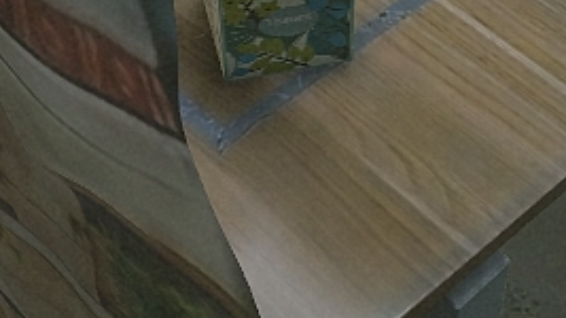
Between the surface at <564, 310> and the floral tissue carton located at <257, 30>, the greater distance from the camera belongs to the surface at <564, 310>.
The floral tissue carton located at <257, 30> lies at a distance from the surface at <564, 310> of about 1.05 metres.
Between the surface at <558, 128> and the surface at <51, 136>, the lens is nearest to the surface at <51, 136>.
